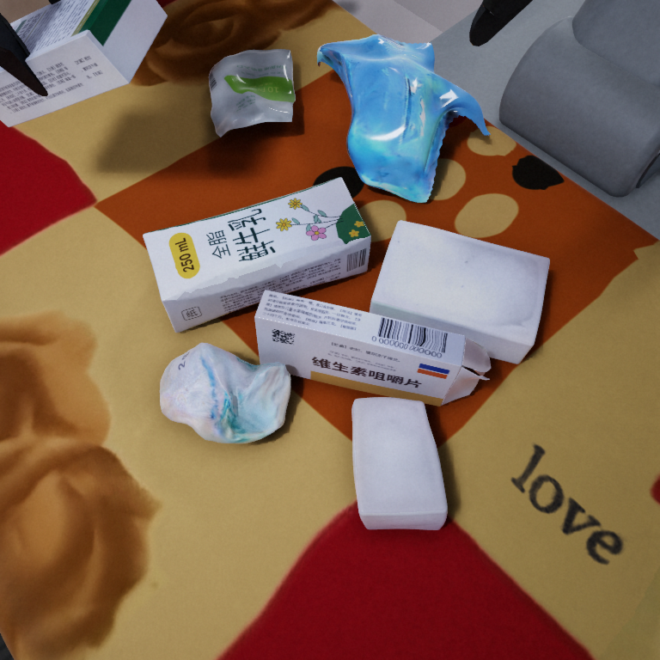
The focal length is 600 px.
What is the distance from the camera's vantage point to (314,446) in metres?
0.33

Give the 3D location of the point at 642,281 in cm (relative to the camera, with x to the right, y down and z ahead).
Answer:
(19.1, -3.0, 36.8)

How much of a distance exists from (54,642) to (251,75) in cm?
37.2

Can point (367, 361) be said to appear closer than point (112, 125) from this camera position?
Yes

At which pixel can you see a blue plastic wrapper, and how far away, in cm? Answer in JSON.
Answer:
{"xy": [396, 132], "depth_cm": 37.8}

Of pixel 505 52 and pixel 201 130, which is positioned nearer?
pixel 201 130

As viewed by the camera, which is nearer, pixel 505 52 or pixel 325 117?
pixel 325 117

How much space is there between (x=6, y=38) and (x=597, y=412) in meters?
0.35

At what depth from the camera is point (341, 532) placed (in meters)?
0.30

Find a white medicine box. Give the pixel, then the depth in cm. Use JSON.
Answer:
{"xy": [320, 328], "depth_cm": 30.3}

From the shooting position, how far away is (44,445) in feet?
1.08

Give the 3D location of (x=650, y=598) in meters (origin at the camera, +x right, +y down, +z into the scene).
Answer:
(0.153, 0.128, 0.287)

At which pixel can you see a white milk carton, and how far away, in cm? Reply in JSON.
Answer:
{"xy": [212, 249], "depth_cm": 33.8}

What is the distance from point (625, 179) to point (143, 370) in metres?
0.60

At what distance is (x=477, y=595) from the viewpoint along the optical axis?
0.949ft

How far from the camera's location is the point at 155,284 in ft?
1.23

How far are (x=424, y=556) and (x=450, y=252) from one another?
0.17 metres

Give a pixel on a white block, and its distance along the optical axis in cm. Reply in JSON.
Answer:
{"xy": [385, 433], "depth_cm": 29.6}

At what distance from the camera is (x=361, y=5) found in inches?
52.39

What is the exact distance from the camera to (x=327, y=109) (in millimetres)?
443

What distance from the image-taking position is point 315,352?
318 mm
